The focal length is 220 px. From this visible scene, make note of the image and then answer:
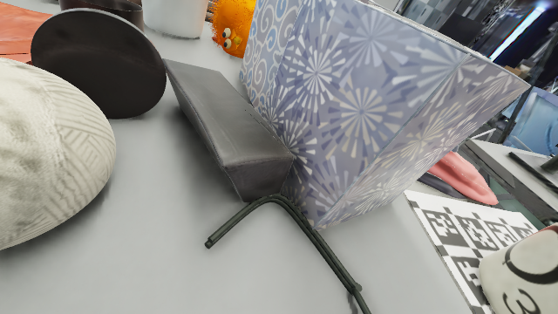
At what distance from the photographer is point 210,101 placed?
150 millimetres

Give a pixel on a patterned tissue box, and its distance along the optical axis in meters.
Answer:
[351,112], 0.116 meters

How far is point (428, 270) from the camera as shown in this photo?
17.0cm

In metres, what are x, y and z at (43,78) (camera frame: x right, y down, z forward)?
(-0.098, -0.033, 0.090)

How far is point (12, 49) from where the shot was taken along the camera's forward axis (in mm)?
143

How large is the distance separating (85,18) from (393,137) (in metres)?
0.18

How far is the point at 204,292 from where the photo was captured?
11.0 cm

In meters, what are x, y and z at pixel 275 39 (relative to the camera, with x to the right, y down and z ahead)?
(-0.003, -0.112, 0.207)

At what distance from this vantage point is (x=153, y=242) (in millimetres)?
118

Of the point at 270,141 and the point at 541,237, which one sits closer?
the point at 270,141

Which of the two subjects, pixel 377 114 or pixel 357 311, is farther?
pixel 357 311

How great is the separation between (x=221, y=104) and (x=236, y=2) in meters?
0.22

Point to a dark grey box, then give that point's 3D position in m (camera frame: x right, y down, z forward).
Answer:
[226,118], at (-0.034, -0.025, 0.138)

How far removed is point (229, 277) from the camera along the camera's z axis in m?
0.12

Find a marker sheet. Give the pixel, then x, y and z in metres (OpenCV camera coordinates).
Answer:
(465, 248), at (0.182, 0.089, 0.213)

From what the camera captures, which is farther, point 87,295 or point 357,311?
point 357,311

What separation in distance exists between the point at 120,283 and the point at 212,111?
0.10m

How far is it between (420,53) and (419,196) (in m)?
0.21

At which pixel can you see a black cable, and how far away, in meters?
(323, 251), 0.147 meters

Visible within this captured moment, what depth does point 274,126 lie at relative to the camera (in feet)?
0.60

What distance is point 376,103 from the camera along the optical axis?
10.4cm
